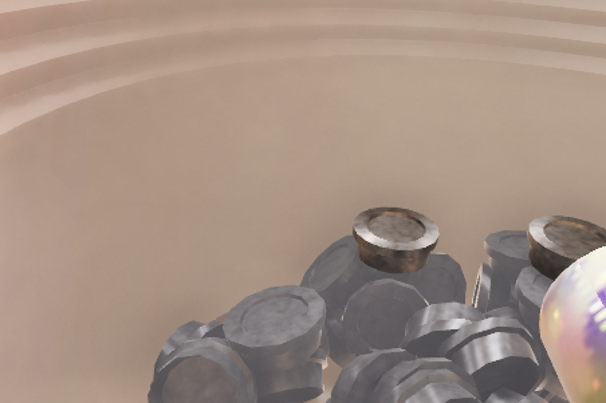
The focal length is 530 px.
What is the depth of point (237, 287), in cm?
15.4
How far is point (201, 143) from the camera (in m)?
0.127
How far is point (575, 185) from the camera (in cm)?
15.9
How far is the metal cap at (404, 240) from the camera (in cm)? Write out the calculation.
Actual size ~ 2.2 cm
Edges: (355, 240), (438, 240)
Size in pixels = 438 - 355 = 83 px
Depth = focal length * actual size / size in pixels = 530 * 2.2 / 83 = 14.0 cm
